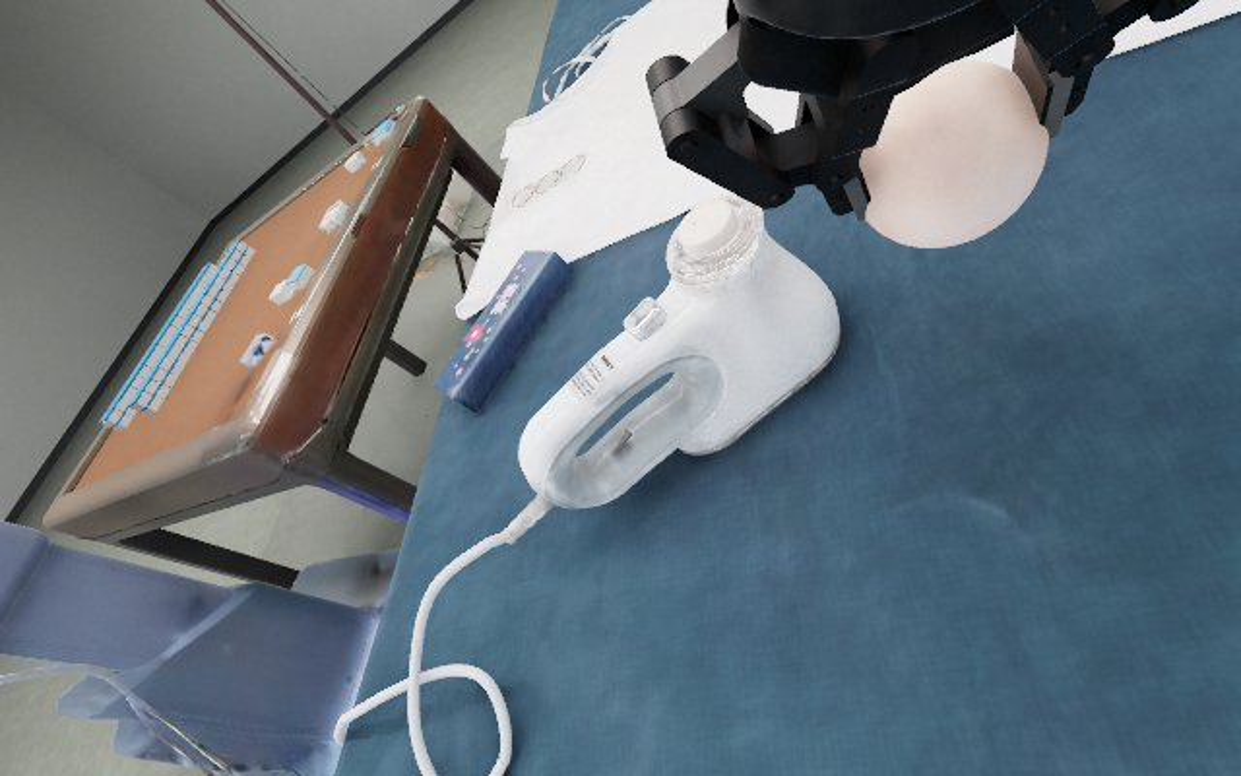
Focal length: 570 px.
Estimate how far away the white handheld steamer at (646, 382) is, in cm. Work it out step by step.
Physical span ≈ 18.1 cm
Edges: (529, 482), (794, 257)
Span in pixels = √((794 − 529)² + (482 − 257)²) = 348 px
Depth = focal length × physical span ÷ span in pixels = 570 × 18.1 ÷ 348 = 29.6 cm
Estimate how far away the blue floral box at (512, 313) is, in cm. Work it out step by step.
Physical span ≈ 15.8 cm
Edges: (453, 400), (555, 252)
Span in pixels = √((555 − 453)² + (400 − 252)²) = 180 px
Depth = focal length × physical span ÷ span in pixels = 570 × 15.8 ÷ 180 = 50.0 cm
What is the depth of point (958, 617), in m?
0.23
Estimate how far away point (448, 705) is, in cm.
35.4
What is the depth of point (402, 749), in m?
0.36
